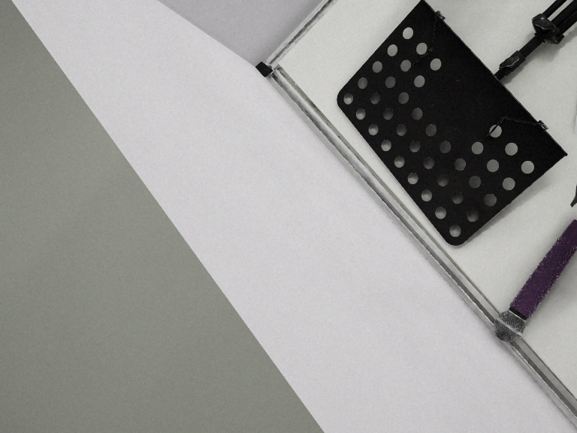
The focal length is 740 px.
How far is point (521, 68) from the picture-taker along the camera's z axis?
1.370m

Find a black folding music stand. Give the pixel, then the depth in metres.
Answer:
(472,104), 1.344 metres

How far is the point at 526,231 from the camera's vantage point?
4.358ft

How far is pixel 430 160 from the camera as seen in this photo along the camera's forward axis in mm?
1417

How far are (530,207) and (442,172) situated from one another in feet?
0.542

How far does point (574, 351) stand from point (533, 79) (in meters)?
0.486

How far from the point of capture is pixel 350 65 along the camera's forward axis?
1.512 meters

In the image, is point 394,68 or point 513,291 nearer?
point 513,291

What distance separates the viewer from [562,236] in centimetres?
127.6

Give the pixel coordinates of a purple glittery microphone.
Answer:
[551, 269]

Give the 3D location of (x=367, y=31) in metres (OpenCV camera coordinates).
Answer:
(0.160, -0.374, 1.506)

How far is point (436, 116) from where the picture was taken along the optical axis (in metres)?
1.384

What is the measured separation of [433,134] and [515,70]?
0.183 meters

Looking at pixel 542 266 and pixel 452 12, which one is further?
pixel 452 12

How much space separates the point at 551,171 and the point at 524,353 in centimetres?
32.6

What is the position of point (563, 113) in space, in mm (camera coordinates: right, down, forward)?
(486, -183, 1329)

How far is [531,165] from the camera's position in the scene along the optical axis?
52.73 inches

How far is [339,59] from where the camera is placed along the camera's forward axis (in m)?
1.524

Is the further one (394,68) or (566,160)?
(394,68)
